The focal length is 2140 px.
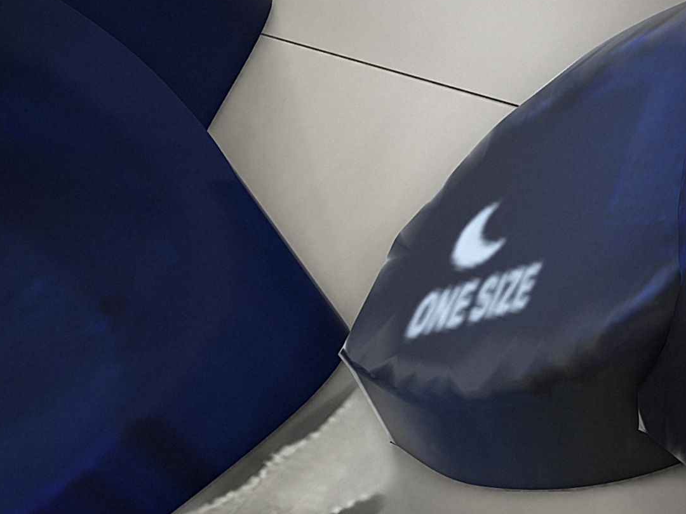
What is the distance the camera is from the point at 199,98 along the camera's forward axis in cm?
52.6

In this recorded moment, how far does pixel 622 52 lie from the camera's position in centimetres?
38.9

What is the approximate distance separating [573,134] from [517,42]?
0.109 m

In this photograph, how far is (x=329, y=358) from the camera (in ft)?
1.435

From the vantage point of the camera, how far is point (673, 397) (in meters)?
0.354

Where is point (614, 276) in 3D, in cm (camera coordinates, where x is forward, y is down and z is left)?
(36.5, 0.3, -4.6)

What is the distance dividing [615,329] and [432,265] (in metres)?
0.051

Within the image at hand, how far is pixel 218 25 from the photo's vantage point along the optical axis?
0.534m

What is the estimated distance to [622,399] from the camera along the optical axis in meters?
0.366

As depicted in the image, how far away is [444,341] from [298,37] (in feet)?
0.562

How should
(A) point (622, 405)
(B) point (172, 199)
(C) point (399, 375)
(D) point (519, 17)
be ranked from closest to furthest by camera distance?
(A) point (622, 405) < (C) point (399, 375) < (B) point (172, 199) < (D) point (519, 17)

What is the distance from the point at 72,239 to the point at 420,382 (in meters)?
0.085

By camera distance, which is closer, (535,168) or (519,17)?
(535,168)

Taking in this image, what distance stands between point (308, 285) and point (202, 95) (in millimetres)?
109

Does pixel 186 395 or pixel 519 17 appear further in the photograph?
pixel 519 17

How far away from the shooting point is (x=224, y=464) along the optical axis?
0.431 meters

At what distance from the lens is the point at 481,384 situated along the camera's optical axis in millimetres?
376

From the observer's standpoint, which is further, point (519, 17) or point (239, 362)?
point (519, 17)

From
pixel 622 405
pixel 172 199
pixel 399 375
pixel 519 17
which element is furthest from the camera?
pixel 519 17

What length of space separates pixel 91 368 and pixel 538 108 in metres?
0.103

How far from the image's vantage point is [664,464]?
377 mm

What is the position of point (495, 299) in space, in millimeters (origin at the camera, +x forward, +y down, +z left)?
(384, 8, -27)

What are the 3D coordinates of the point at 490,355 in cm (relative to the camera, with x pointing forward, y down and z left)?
(37.8, 1.7, -2.6)
